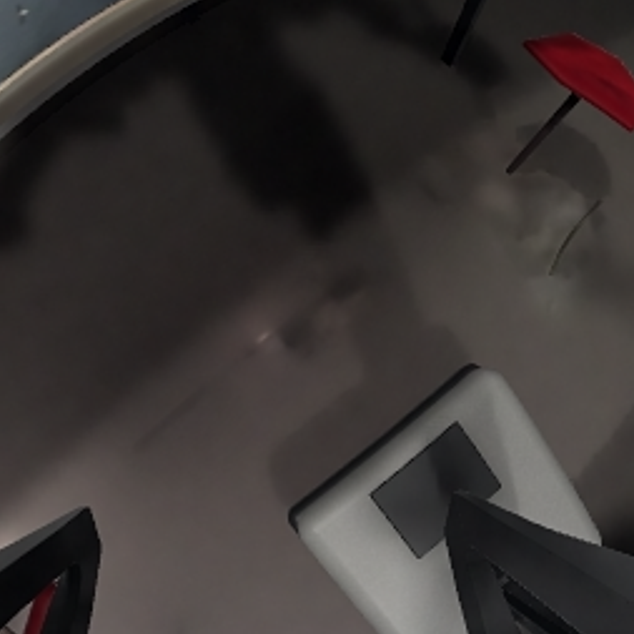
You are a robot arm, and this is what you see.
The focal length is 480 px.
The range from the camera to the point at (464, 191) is 1126mm.
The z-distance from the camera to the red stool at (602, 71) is 736mm.
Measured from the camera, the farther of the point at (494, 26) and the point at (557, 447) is the point at (494, 26).
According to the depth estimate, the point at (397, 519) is 737mm from the camera.
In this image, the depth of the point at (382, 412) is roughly 982mm.
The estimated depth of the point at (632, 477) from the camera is 1009mm.
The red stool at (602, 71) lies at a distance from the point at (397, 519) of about 922mm.
